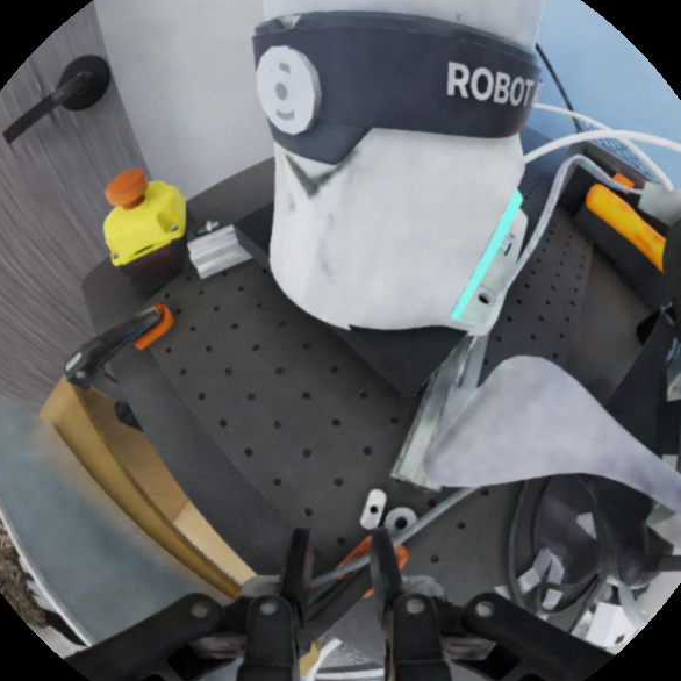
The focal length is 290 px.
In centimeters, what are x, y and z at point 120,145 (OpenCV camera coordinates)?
(-35.8, -31.9, 29.8)

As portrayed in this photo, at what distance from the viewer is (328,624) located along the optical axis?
0.295ft

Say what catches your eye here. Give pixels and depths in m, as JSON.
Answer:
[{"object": "clamp", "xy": [87, 370], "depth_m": 0.157}, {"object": "yellow emergency stop button", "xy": [135, 236], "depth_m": 0.186}]

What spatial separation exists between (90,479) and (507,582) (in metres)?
0.382

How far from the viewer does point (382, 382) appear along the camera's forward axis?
0.601ft

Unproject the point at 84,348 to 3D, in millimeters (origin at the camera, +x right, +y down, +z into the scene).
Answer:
(-191, 5, 156)

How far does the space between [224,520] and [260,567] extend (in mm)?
38

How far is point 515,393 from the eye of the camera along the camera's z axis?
0.041 m

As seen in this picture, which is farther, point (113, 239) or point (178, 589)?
point (113, 239)

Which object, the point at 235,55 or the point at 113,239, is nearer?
the point at 113,239

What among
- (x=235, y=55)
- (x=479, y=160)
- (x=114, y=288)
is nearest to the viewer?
(x=479, y=160)

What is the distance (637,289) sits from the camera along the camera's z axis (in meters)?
0.243

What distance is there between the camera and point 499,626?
0.038 meters

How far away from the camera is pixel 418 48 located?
0.149ft

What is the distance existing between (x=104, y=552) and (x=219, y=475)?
4.44 inches

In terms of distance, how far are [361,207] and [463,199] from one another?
0.038 metres

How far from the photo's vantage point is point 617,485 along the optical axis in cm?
9.2

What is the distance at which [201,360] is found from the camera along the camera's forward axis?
0.190 m
